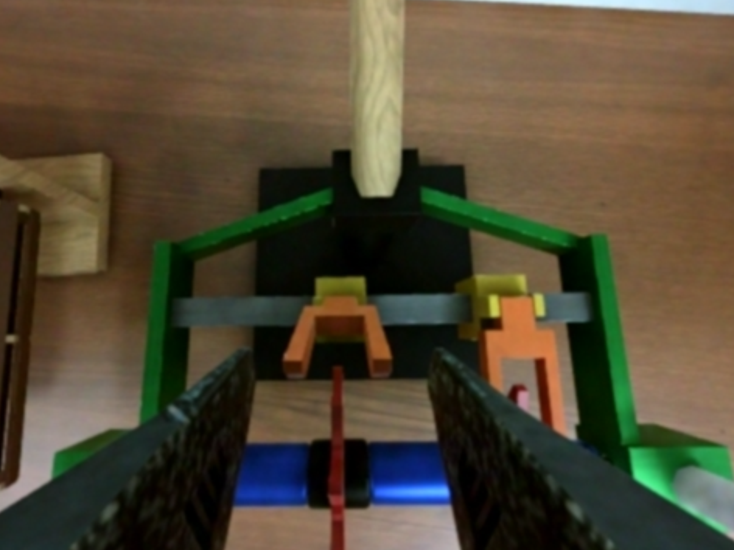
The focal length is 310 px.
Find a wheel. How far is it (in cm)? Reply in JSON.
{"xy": [333, 488], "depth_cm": 9.0}
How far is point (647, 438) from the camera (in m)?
0.122
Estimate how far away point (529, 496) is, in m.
0.048
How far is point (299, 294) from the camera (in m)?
0.240
